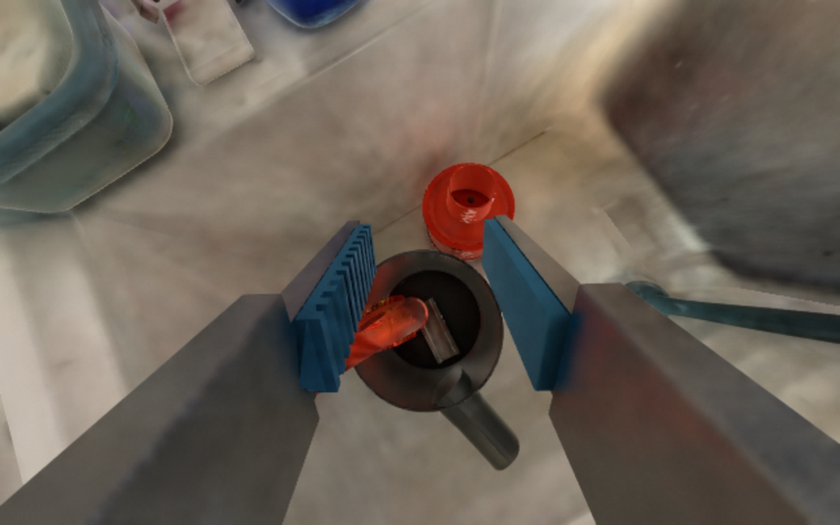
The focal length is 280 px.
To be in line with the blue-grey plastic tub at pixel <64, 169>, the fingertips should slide 7.7 inches to the left.
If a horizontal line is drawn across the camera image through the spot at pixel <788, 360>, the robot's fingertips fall above it.
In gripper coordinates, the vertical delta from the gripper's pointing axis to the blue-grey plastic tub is 0.5 inches up.
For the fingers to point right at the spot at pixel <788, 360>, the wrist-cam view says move down.
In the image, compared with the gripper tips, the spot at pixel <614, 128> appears higher.
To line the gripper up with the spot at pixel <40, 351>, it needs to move 8.0 inches to the left.
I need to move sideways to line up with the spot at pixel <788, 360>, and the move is 12.3 inches to the right.
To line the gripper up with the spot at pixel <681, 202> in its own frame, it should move 11.9 inches to the right and 1.9 inches down.
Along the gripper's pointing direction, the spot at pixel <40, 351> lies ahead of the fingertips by 1.1 inches.
